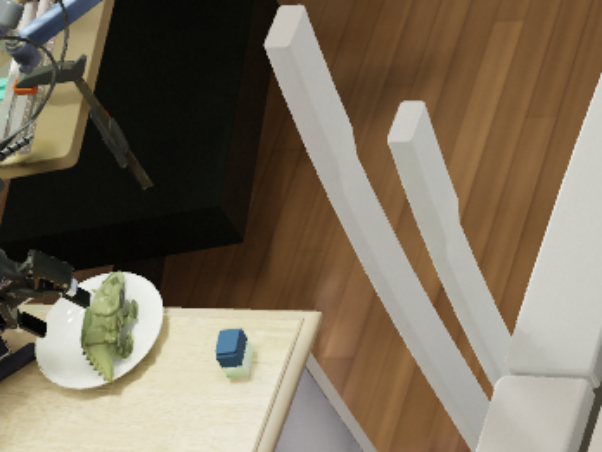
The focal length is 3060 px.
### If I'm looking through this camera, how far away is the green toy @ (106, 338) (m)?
3.69 m.

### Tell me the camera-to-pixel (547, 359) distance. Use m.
2.35 m.

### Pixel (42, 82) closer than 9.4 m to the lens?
Yes.

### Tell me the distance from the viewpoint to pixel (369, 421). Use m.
4.71 m.

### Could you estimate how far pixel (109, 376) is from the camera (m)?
3.67 m.

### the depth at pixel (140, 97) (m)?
4.99 m.

